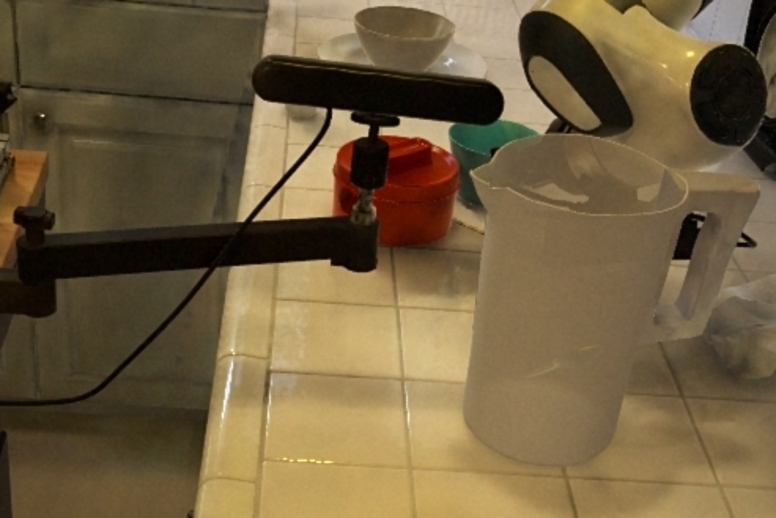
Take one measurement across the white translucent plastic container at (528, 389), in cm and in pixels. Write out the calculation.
True size: about 23.3 cm
Edges: (542, 465), (624, 145)
Size in the image = sqrt((624 - 542)^2 + (465 - 145)^2) = 330 px
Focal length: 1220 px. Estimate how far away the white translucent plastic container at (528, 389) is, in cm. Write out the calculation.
Depth = focal length * true size / size in the image = 1220 * 23.3 / 330 = 86.1 cm
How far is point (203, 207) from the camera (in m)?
2.09
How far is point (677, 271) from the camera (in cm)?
115.1
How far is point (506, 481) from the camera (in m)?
0.86
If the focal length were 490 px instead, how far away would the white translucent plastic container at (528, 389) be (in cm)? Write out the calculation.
Depth = focal length * true size / size in the image = 490 * 23.3 / 330 = 34.6 cm
